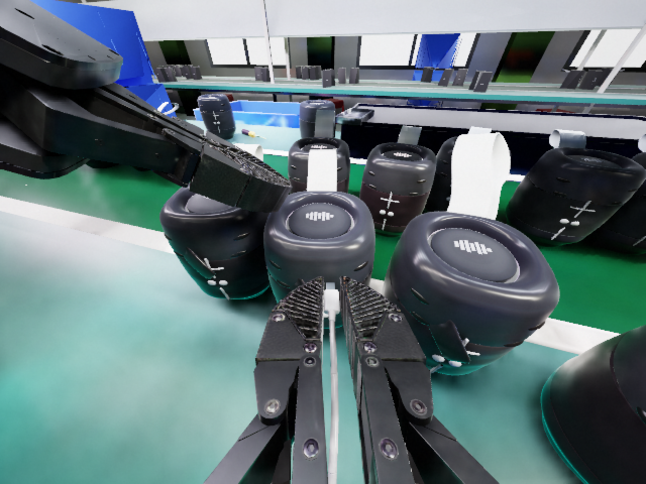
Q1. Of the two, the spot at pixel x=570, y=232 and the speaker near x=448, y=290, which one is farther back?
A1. the spot at pixel x=570, y=232

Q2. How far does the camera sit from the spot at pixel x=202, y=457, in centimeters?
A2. 17.6 cm

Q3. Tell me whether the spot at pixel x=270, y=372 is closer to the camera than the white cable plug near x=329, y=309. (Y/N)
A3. Y

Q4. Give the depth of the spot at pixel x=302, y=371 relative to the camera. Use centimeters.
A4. 7.1 cm

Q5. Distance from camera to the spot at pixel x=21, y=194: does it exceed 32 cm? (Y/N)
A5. Y

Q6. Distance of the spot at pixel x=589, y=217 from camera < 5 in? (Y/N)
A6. N

